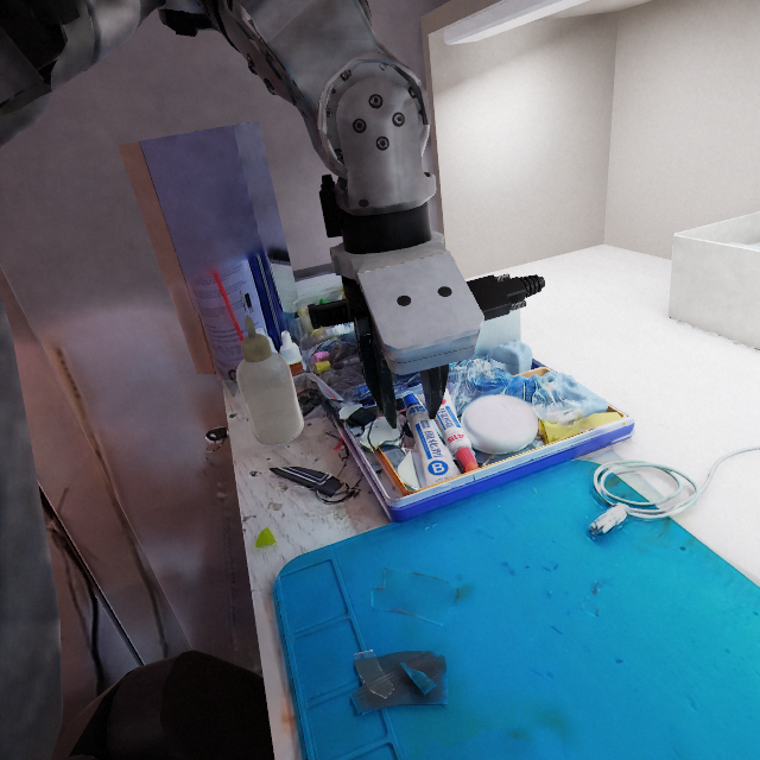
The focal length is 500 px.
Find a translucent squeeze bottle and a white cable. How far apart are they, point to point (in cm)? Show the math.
Translucent squeeze bottle: at (280, 401), depth ≈ 35.8 cm
White cable: at (602, 520), depth ≈ 25.5 cm
Gap in the image plane ≈ 19.2 cm
Depth gap = 35.8 - 25.5 = 10.3 cm
Distance = √(gap in the image plane² + depth gap²) = √(19.2² + 10.3²) = 21.8 cm
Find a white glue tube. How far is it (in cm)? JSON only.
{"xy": [439, 461], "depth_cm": 30.6}
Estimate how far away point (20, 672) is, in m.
0.179
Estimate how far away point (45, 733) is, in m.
0.201
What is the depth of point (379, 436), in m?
0.332
